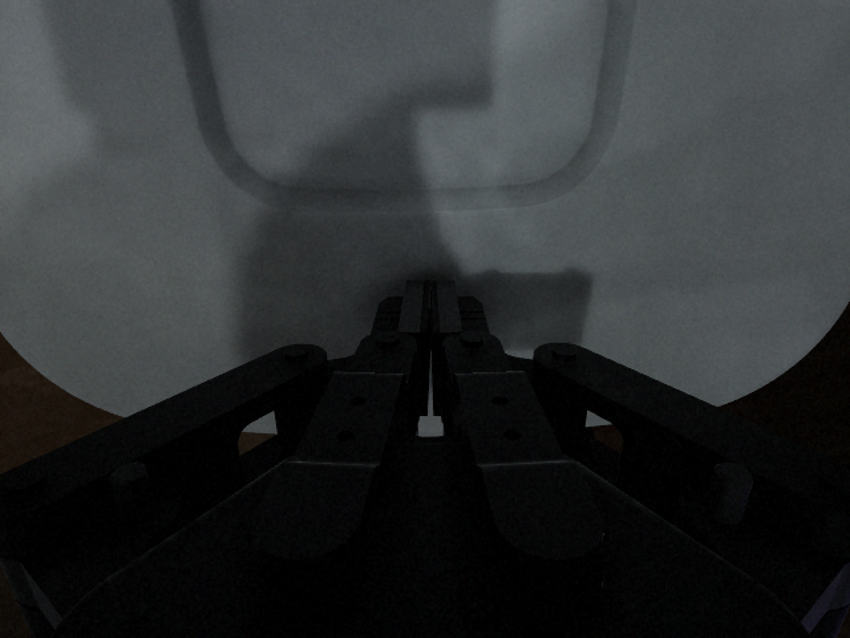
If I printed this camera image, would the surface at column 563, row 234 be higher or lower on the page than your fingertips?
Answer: higher
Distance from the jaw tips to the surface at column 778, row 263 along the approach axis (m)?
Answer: 0.01 m
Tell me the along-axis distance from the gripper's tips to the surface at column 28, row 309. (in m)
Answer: 0.01 m
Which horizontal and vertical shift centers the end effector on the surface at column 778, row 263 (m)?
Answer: right by 0.10 m and up by 0.01 m
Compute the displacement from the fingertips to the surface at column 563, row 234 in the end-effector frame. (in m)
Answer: right by 0.04 m, up by 0.02 m and forward by 0.01 m
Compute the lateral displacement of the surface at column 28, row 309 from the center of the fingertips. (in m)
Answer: left by 0.12 m
